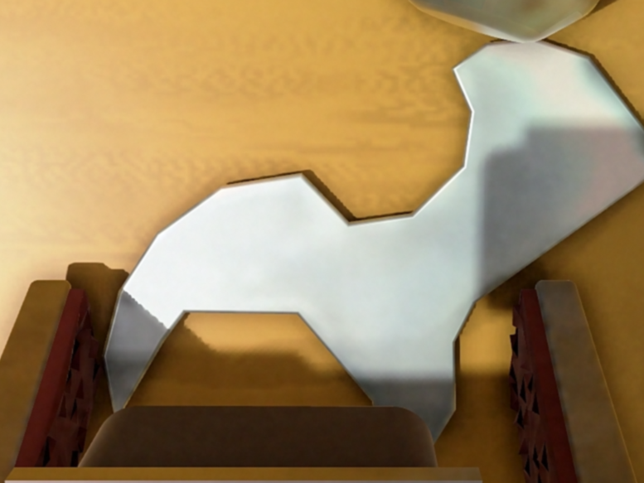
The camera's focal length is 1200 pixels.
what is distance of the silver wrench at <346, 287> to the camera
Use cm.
16.7 centimetres
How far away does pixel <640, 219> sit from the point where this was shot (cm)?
16.7 centimetres
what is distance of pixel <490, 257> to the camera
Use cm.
16.6 centimetres
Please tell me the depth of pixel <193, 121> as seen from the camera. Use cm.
16.7 centimetres
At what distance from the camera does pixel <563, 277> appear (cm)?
16.9 centimetres
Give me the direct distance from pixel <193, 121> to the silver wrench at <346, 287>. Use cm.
3.2 centimetres
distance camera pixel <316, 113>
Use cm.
16.6 centimetres
